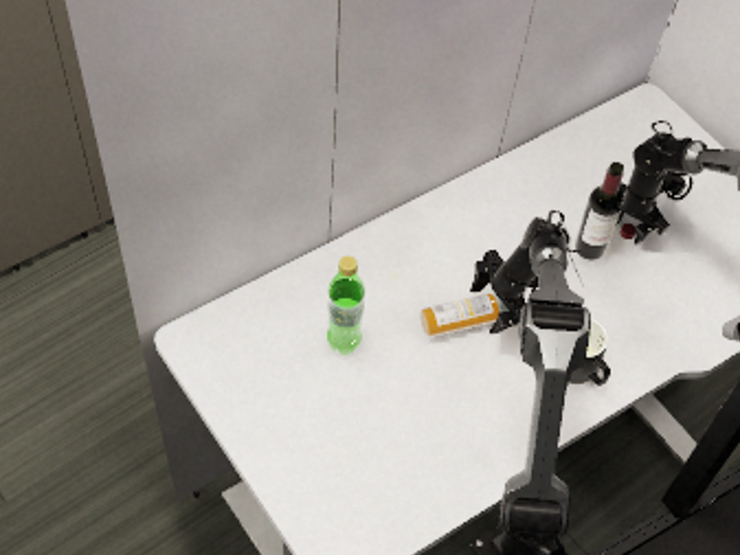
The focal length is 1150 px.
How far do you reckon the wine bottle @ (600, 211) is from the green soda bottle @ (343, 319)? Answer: about 0.51 m
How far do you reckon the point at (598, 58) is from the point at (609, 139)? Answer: about 0.17 m
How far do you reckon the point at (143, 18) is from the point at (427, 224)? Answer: about 0.85 m
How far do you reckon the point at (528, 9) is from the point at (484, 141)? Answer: about 0.32 m
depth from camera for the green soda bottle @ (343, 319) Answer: about 1.95 m
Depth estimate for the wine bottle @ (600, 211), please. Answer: about 2.09 m
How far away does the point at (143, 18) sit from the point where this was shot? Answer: about 1.53 m
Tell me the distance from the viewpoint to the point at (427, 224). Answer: about 2.24 m
